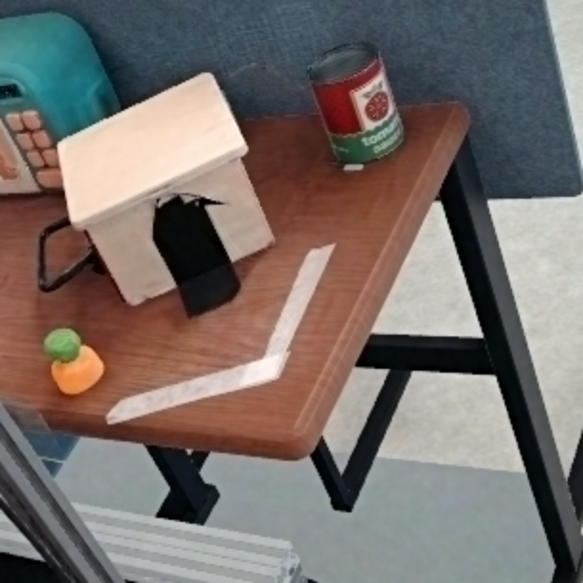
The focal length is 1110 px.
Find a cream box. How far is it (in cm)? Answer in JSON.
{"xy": [180, 194], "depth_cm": 86.3}
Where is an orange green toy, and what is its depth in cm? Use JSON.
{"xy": [75, 373], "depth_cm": 84.9}
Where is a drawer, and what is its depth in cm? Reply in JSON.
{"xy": [88, 259], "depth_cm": 92.0}
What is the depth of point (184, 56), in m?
1.067
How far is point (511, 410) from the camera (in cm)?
114.1
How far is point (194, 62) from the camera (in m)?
1.067
